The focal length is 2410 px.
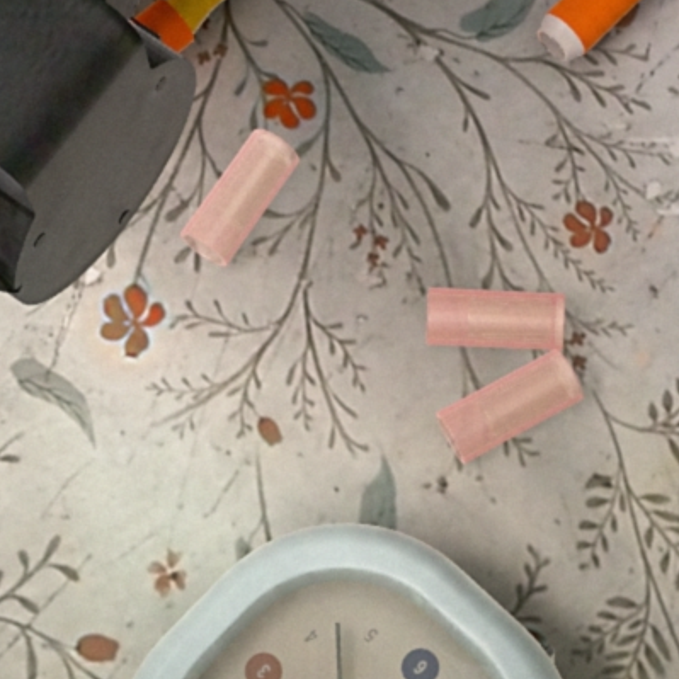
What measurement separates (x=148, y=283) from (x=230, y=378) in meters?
0.035

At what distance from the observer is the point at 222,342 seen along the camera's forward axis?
635mm

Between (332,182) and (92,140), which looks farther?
(332,182)

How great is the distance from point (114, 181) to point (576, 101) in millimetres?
214

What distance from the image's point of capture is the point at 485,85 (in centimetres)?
65.3

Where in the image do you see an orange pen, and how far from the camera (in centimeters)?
[181, 29], 64.9 centimeters

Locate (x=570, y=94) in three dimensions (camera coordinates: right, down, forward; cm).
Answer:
(6.2, -6.6, 65.1)

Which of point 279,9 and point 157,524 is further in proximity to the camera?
point 279,9

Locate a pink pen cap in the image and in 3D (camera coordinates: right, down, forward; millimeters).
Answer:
(208, 223), at (-34, -30, 628)

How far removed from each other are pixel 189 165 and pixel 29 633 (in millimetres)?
133

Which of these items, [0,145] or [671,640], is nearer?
[0,145]

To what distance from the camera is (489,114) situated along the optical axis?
650mm

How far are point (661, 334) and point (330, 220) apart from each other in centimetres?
9.3

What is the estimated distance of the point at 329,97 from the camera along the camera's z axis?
25.78 inches

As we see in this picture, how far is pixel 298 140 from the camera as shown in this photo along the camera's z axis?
65.2cm

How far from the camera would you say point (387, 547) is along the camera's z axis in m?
0.571

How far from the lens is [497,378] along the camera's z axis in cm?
62.8

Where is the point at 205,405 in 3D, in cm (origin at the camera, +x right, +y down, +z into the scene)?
(-3.5, 1.7, 63.0)

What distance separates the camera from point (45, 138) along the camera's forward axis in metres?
0.425
